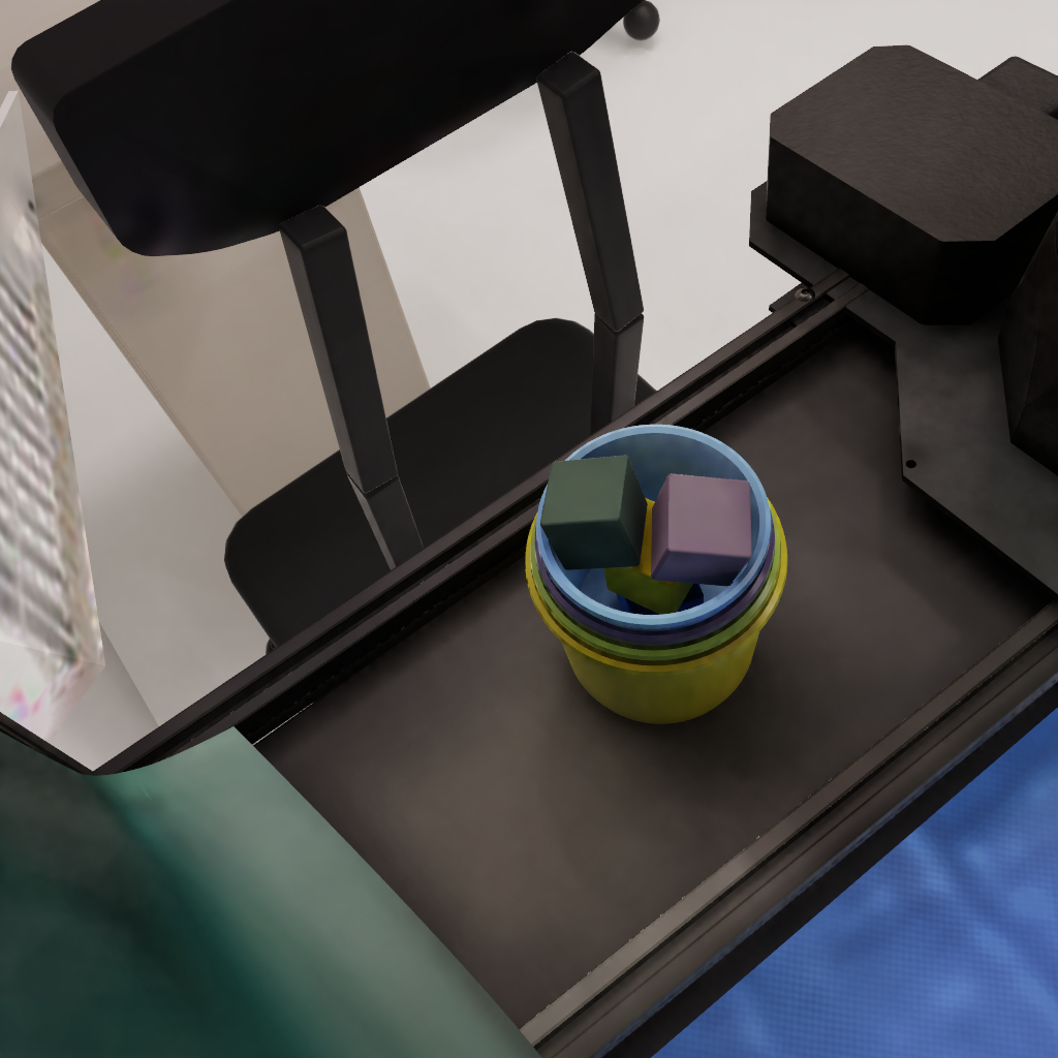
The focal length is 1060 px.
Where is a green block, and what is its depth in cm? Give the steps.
Position in the image: (587, 534)
Opposite edges: (591, 457), (596, 568)
Apparent span = sqrt((596 - 591)^2 + (568 - 457)^2) = 111 px
Physical span: about 3.4 cm
Distance from the camera = focal length * physical span / apparent span = 1060 * 3.4 / 111 = 32.5 cm
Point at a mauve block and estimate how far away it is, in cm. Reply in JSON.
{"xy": [696, 546], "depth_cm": 30.5}
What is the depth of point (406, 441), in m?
0.94
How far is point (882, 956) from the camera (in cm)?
33.6
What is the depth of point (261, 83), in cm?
39.8
